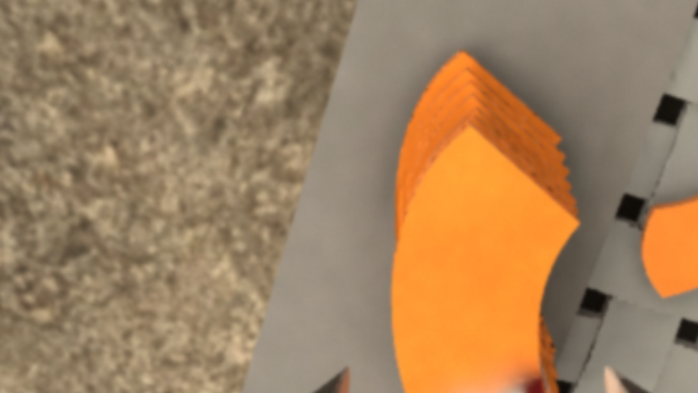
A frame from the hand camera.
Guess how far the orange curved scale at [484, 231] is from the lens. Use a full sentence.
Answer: In camera coordinates, the orange curved scale at [484, 231] has a depth of 0.241 m.
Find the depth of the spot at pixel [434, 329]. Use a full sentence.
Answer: The camera is separated from the spot at pixel [434, 329] by 0.251 m.
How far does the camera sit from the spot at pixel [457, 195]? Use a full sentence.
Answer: From the lens, the spot at pixel [457, 195] is about 0.239 m away.
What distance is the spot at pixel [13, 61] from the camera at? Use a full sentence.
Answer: Seen from the camera, the spot at pixel [13, 61] lies at a depth of 0.693 m.
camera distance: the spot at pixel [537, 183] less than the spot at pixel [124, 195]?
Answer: Yep
